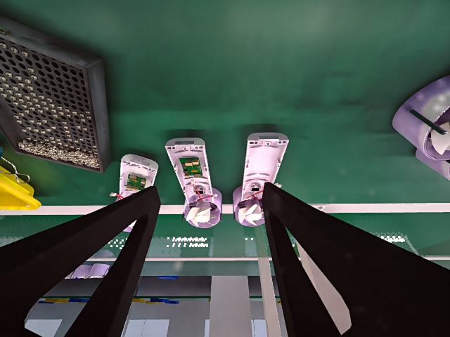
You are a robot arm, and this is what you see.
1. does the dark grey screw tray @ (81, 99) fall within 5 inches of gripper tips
No
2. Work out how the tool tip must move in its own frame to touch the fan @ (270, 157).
Right by 2.5 inches, then down by 1.2 inches, then forward by 4.0 inches
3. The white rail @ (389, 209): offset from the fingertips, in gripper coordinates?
Right by 13.8 inches, then down by 7.3 inches, then forward by 6.6 inches
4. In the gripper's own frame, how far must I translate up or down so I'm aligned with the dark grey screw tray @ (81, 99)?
Up by 1.5 inches
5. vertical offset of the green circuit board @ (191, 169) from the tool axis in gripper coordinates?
Down by 1.8 inches
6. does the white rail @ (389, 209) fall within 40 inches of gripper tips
Yes
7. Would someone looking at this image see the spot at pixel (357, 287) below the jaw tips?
Yes
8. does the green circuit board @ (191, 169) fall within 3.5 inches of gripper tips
No
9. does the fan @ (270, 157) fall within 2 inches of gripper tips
No
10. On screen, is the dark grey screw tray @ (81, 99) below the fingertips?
No
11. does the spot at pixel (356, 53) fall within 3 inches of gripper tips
No
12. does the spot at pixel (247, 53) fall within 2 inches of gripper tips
No
